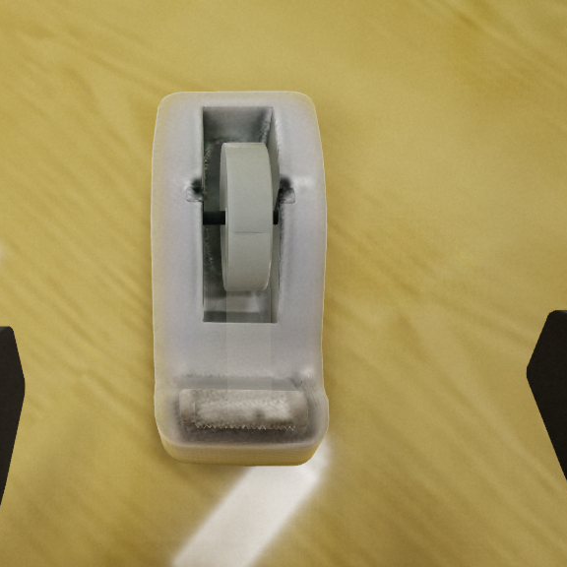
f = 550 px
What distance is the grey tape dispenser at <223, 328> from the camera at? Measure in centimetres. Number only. 16.8
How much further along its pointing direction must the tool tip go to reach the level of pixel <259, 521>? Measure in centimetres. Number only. 3.3
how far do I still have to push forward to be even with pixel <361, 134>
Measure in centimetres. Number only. 15.3
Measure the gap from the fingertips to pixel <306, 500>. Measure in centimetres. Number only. 10.1
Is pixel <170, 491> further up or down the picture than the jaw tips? down
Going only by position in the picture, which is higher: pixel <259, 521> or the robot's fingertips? the robot's fingertips
